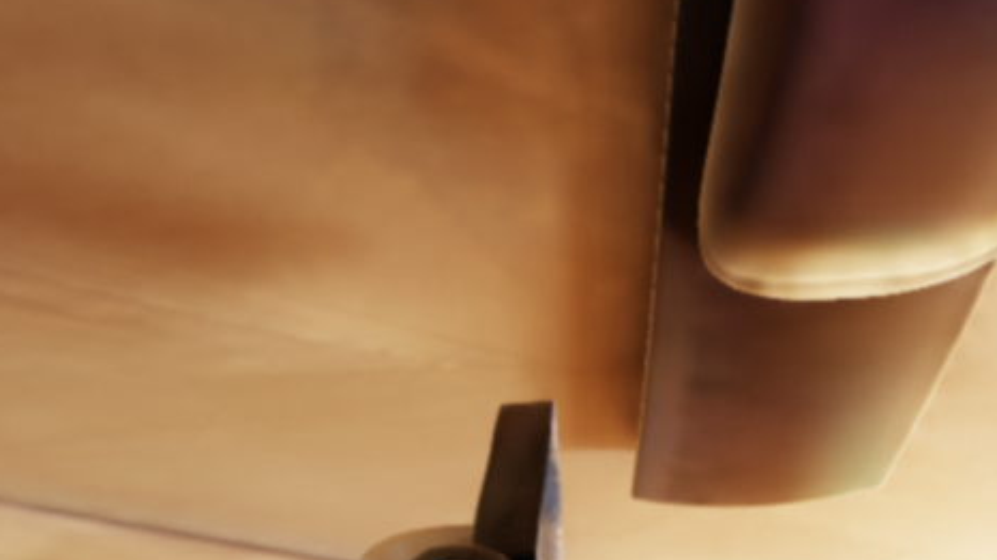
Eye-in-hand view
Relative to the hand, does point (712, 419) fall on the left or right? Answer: Left.
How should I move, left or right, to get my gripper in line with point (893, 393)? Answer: Right.
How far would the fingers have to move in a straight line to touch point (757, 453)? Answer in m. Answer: 0.030 m.
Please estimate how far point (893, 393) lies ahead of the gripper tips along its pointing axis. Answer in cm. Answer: 1.5 cm.
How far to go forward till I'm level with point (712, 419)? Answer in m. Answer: 0.016 m.
